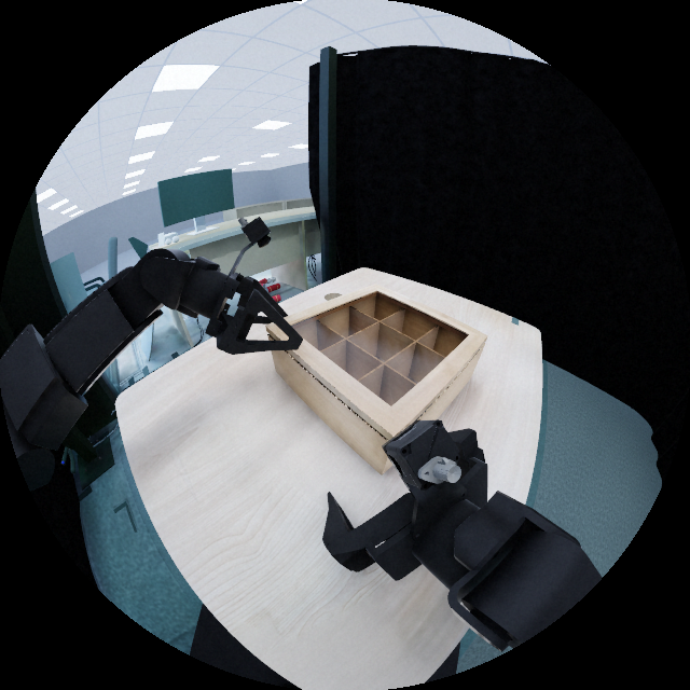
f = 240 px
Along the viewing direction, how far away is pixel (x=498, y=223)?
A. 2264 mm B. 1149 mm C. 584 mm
B.
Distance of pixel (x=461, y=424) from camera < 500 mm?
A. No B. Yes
B.
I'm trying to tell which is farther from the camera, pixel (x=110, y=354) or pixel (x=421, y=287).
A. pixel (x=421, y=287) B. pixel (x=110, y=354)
A.
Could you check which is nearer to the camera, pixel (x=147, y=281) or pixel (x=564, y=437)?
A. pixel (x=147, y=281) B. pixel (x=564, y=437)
A.
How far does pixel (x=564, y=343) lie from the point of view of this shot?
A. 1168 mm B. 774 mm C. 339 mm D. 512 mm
A.
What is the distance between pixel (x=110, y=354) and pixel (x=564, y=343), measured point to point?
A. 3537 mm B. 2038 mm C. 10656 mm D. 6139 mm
B.
